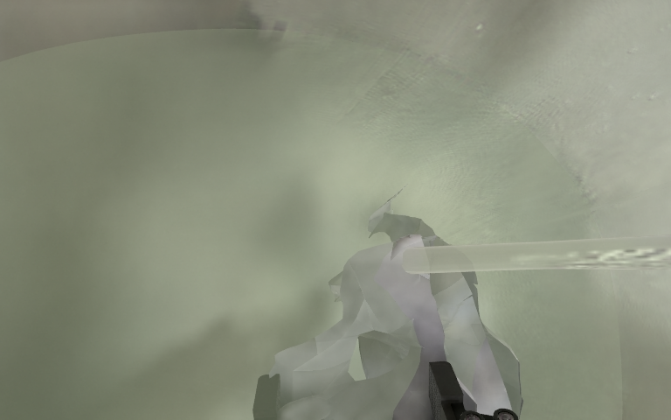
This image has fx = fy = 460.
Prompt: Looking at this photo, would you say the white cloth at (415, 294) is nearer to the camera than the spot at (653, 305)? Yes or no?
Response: Yes.

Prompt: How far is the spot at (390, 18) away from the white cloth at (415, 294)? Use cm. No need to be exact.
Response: 11

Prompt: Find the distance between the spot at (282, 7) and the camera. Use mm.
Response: 158

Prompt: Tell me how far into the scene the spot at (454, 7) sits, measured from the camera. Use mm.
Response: 191

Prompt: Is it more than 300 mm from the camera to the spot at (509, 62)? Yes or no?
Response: No.

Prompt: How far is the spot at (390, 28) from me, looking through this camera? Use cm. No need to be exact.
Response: 19

